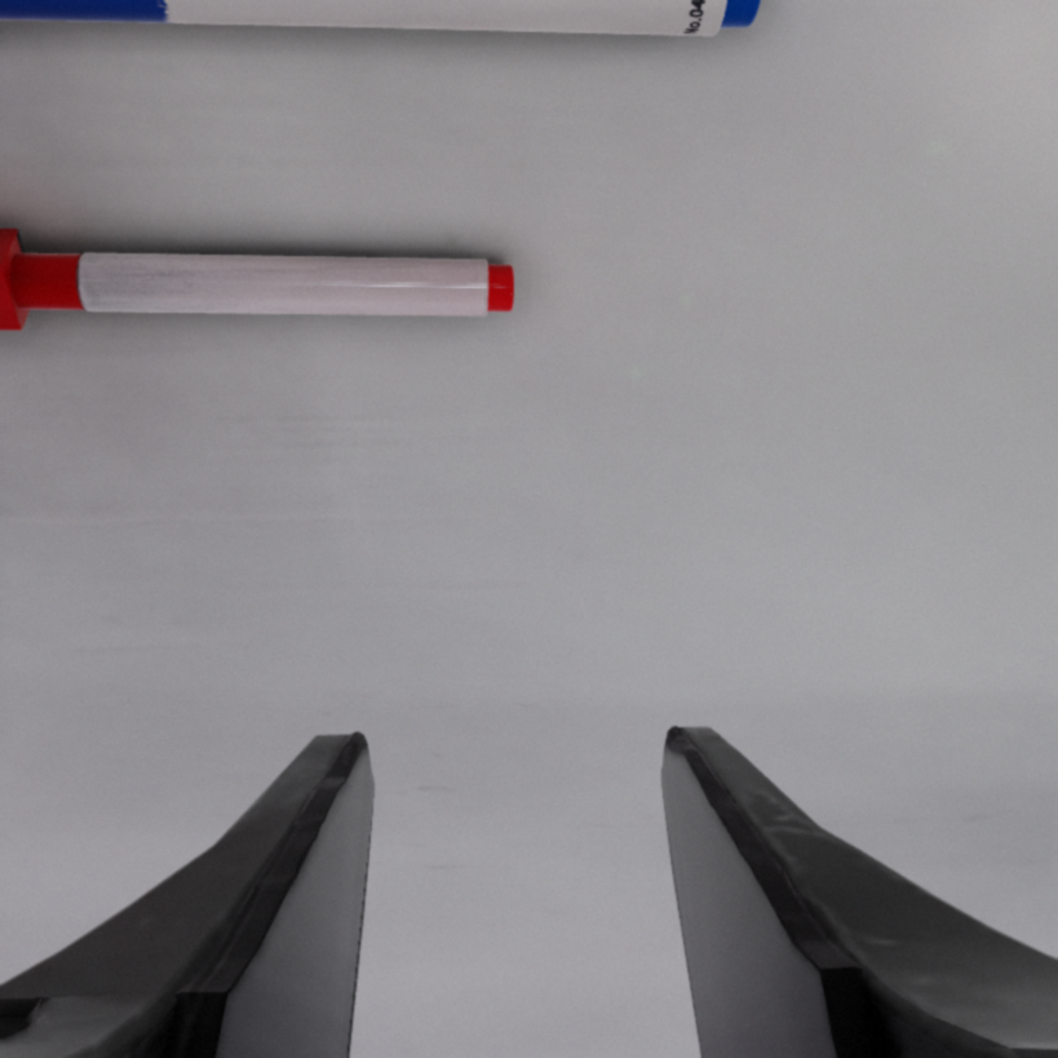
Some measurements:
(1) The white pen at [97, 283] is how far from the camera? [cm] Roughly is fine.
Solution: It's roughly 19 cm from the lens.
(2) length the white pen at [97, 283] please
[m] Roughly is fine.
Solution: Estimated 0.07 m.
